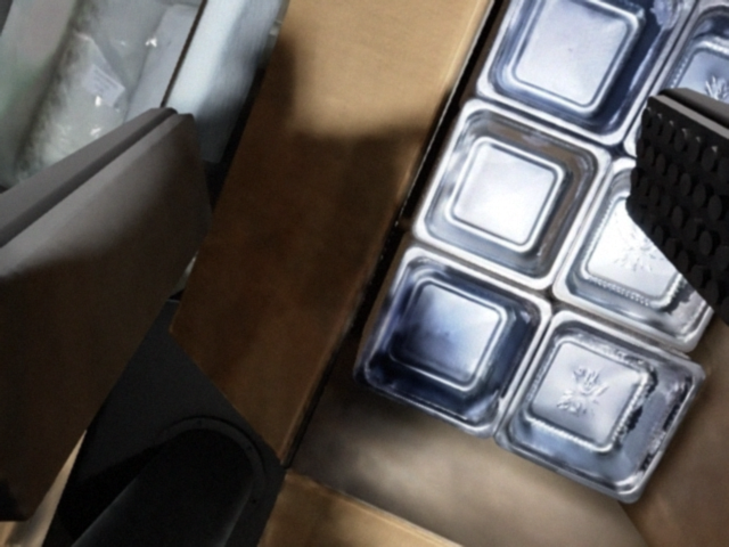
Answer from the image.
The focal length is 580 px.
A string stretched from the spot at pixel (428,464) to the clear tray at (510,214) would measure 0.19 metres.
A string stretched from the spot at pixel (139,166) to the spot at pixel (338,298) would measure 0.20 metres.
A string stretched from the spot at pixel (280,278) to the spot at pixel (171,34) would measure 0.99 metres.
A string stretched from the spot at pixel (671,129) to the spot at pixel (108,19) would measure 1.24 metres.
The distance from the camera to the clear tray at (510,214) is 0.42 metres.
